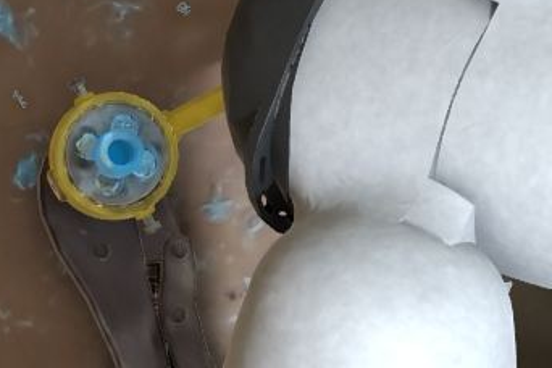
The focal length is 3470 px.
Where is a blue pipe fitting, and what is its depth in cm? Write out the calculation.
Position in the image: (117, 155)
Endpoints: (96, 164), (141, 142)
Size in pixels = √((141 − 96)² + (164 − 142)²) = 50 px
Real size ≈ 2.3 cm
Depth = focal length × real size ÷ size in pixels = 3470 × 2.3 ÷ 50 = 159.6 cm
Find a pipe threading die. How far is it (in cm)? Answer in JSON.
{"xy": [71, 155], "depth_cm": 157.0}
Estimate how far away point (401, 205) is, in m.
1.211
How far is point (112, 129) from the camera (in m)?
1.575
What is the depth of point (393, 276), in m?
1.180
